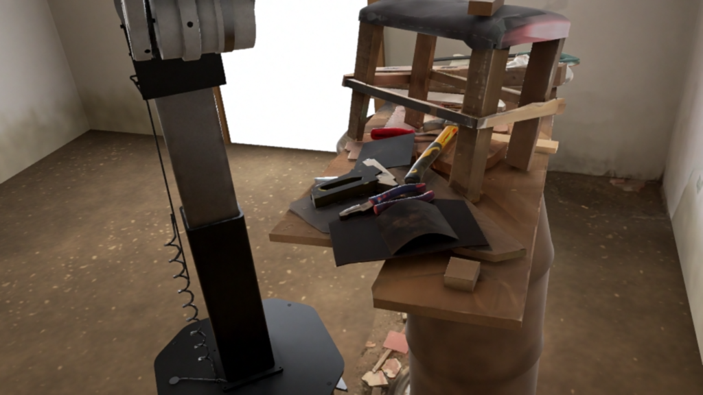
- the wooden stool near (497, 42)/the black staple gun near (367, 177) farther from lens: black staple gun
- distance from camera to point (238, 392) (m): 1.53
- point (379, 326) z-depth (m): 2.08
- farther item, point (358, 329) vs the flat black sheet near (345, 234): point (358, 329)
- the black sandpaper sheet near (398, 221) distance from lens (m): 0.88
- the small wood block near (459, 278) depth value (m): 0.79
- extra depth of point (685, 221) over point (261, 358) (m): 0.70
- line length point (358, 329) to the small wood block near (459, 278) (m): 1.35
